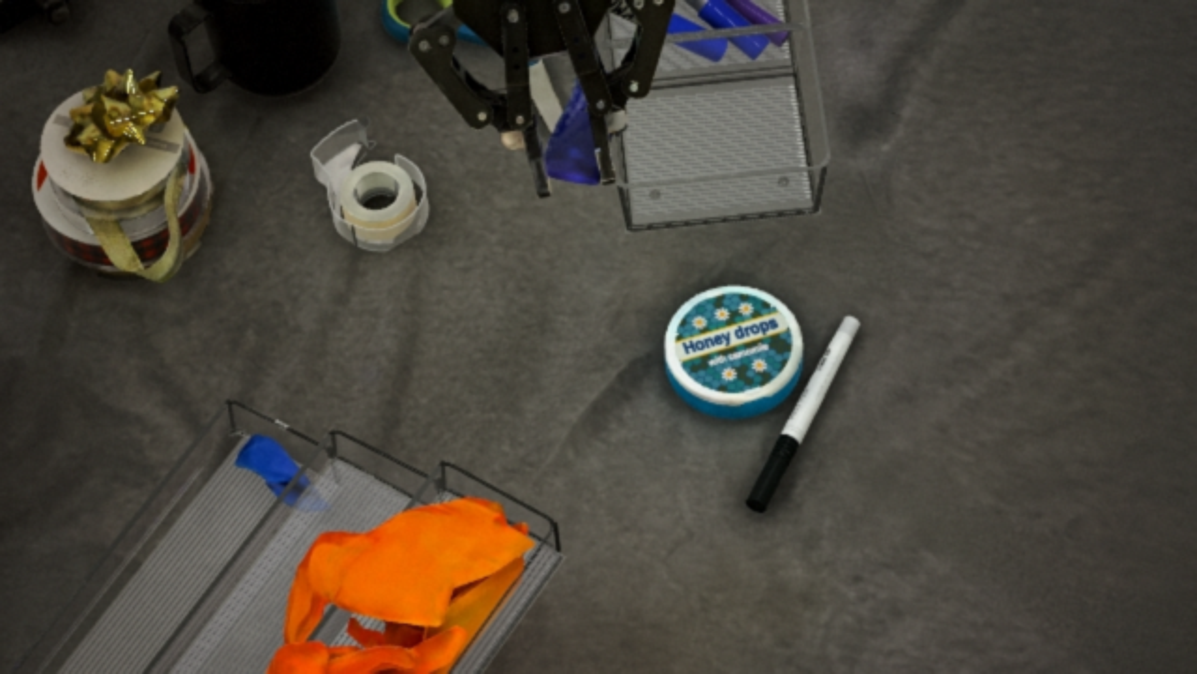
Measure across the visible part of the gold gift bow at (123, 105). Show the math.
Actual span: about 6.7 cm
Opposite edges: (74, 151), (160, 72)
Span in pixels = sqrt((160 - 74)^2 + (151 - 72)^2) = 117 px
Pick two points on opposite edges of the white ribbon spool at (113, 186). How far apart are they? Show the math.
Actual span: about 7.8 cm
Opposite edges: (50, 182), (181, 191)
Span in pixels = sqrt((181 - 50)^2 + (191 - 182)^2) = 131 px
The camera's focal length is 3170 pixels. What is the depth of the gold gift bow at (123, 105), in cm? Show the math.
Distance = focal length * actual span / span in pixels = 3170 * 6.7 / 117 = 181.5 cm
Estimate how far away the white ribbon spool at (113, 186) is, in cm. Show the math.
Distance = focal length * actual span / span in pixels = 3170 * 7.8 / 131 = 188.7 cm
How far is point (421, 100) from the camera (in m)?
1.921
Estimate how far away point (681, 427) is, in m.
1.793
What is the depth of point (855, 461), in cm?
177.3
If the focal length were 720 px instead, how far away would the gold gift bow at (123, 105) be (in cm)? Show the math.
Distance = focal length * actual span / span in pixels = 720 * 6.7 / 117 = 41.2 cm
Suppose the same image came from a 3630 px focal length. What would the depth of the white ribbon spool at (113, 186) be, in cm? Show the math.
Distance = focal length * actual span / span in pixels = 3630 * 7.8 / 131 = 216.1 cm
